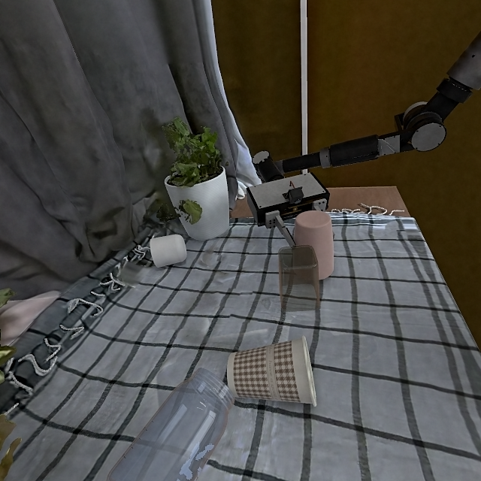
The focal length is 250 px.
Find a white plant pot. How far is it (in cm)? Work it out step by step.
Position in the image: (208, 214)
Endpoints: (164, 182), (225, 173)
Apparent size = sqrt((225 - 164)^2 + (182 - 173)^2) = 62 px
Physical size ≈ 14.8 cm
Depth = focal length * physical size / apparent size = 250 * 14.8 / 62 = 59.7 cm
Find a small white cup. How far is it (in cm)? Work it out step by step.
Position in the image: (161, 249)
Endpoints: (151, 253), (185, 246)
Apparent size = sqrt((185 - 151)^2 + (253 - 246)^2) = 35 px
Physical size ≈ 7.5 cm
Depth = focal length * physical size / apparent size = 250 * 7.5 / 35 = 53.6 cm
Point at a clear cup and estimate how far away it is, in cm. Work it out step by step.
Position in the image: (194, 435)
Endpoints: (150, 419), (206, 463)
Apparent size = sqrt((206 - 150)^2 + (463 - 419)^2) = 71 px
Physical size ≈ 6.8 cm
Depth = focal length * physical size / apparent size = 250 * 6.8 / 71 = 23.9 cm
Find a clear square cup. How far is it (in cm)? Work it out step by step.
Position in the image: (300, 291)
Endpoints: (297, 245), (300, 311)
Apparent size = sqrt((300 - 297)^2 + (311 - 245)^2) = 66 px
Physical size ≈ 10.8 cm
Depth = focal length * physical size / apparent size = 250 * 10.8 / 66 = 40.9 cm
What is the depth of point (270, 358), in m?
0.286
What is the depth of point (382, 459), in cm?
24.7
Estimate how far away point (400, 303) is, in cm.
39.4
